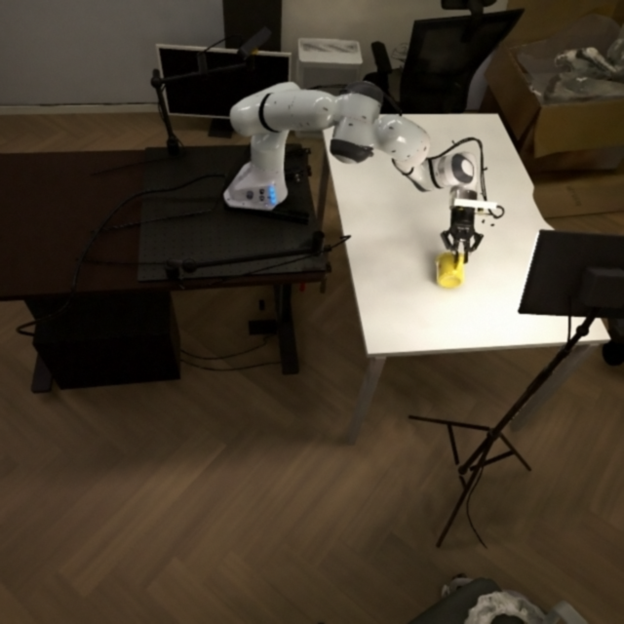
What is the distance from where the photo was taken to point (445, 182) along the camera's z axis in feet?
5.66

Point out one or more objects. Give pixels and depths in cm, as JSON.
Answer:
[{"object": "yellow cup", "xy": [448, 277], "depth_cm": 179.5}, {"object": "black chair", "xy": [453, 41], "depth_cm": 249.8}]

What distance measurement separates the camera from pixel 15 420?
7.337ft

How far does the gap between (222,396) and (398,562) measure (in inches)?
37.62

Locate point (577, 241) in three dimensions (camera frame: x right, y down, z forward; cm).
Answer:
(61.0, -16.2, 126.4)

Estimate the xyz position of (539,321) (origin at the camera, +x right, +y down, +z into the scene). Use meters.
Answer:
(0.743, 0.030, 1.797)

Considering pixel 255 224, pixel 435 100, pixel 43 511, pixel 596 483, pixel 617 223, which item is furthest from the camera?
pixel 617 223

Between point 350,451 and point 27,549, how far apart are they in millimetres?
1235

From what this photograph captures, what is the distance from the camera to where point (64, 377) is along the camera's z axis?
2.22 m

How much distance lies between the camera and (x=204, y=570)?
195.8 cm

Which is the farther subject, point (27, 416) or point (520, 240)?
point (27, 416)

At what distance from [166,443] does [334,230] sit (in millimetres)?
1423

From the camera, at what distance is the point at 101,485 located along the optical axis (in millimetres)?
2109

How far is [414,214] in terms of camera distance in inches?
80.54

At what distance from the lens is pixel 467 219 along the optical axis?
174.6 cm

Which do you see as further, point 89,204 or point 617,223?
point 617,223

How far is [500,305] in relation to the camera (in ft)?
5.98

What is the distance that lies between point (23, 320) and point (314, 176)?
1.72 meters
